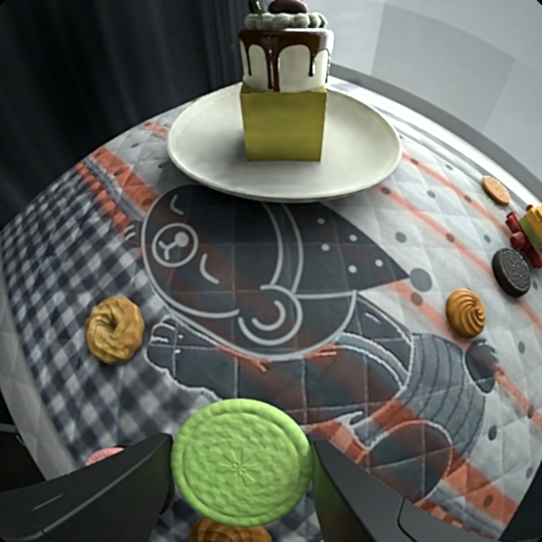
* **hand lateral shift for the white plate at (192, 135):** Left 2 in
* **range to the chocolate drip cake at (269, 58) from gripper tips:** 8 in
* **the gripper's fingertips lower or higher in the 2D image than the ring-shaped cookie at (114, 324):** Lower
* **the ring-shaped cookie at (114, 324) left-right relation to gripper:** Left
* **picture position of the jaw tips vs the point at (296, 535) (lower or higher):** Higher
